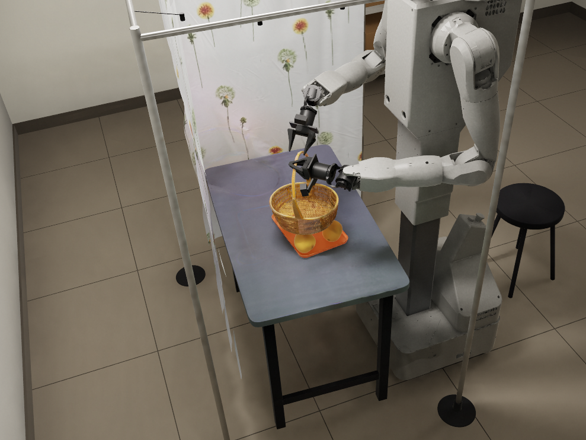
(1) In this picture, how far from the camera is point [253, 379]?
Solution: Looks like 295 cm.
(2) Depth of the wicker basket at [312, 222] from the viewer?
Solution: It's 245 cm away.
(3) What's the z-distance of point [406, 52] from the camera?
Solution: Approximately 205 cm.
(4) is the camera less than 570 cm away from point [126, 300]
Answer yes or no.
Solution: yes
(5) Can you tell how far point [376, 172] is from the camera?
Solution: Depth: 216 cm.
